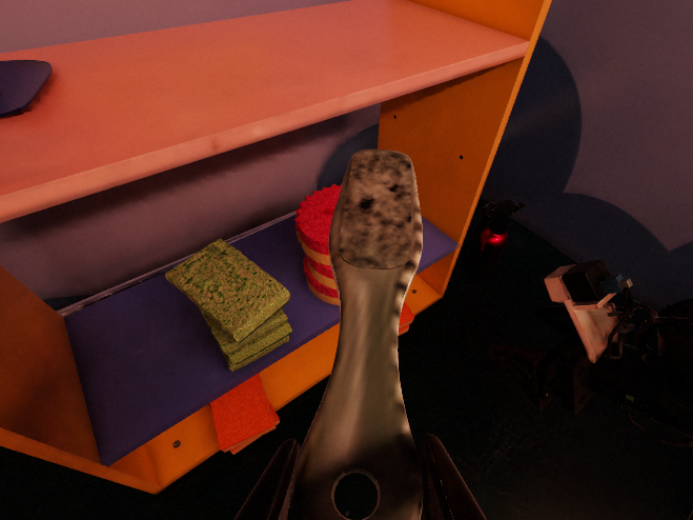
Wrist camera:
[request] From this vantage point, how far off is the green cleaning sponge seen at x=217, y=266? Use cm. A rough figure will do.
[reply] Depth: 37 cm.
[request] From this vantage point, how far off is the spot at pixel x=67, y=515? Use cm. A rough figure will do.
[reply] Depth: 41 cm.
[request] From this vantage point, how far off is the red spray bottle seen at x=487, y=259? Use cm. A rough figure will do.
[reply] Depth: 59 cm.
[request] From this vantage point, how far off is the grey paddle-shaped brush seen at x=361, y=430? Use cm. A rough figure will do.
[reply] Depth: 9 cm.
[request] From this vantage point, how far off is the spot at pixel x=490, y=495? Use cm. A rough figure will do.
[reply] Depth: 41 cm.
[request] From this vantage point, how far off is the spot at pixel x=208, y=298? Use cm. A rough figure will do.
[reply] Depth: 34 cm.
